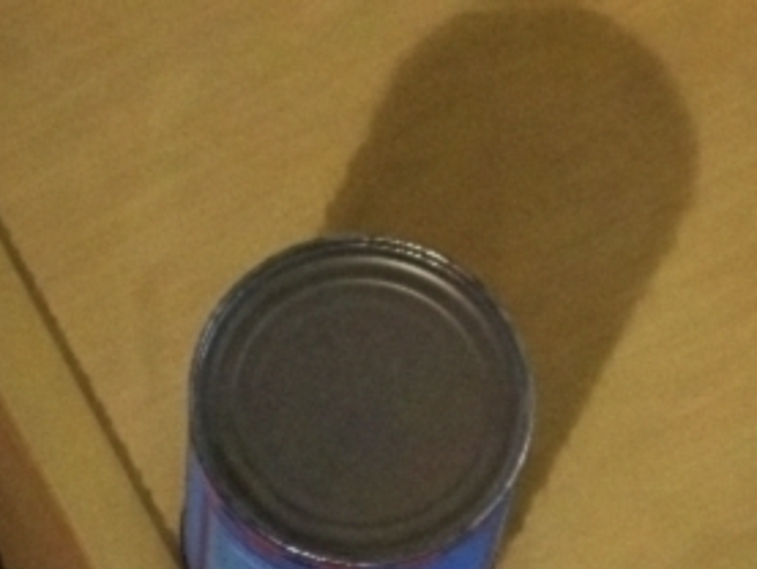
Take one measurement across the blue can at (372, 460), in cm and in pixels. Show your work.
Actual size ≈ 7.2 cm
Edges: (186, 450), (518, 469)
Apparent size = √((518 - 186)² + (469 - 450)²) = 333 px
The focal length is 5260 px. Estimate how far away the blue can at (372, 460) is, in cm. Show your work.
Depth = focal length × actual size / apparent size = 5260 × 7.2 / 333 = 113.7 cm
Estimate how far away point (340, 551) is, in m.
1.134
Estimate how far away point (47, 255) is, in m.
1.262
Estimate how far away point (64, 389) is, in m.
1.248
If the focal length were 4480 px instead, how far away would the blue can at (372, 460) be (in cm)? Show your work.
Depth = focal length × actual size / apparent size = 4480 × 7.2 / 333 = 96.9 cm
